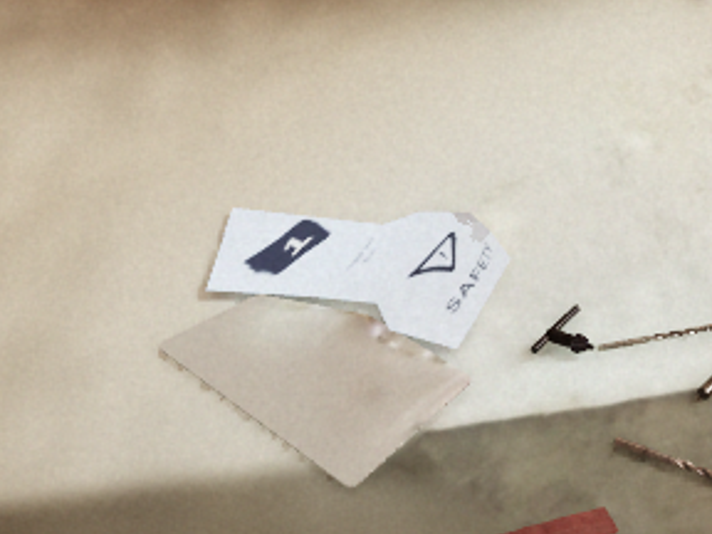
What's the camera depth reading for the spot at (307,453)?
approx. 1.53 m

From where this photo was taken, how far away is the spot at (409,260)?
approx. 1.67 m

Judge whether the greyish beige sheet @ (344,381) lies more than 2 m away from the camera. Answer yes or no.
no

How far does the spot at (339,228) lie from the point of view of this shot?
approx. 1.70 m

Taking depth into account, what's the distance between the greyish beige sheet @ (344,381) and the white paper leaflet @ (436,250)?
approx. 0.15 m

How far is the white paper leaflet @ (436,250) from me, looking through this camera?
approx. 1.68 m

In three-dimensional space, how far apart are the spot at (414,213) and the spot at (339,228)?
approx. 0.06 m

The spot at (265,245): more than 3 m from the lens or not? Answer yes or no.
no

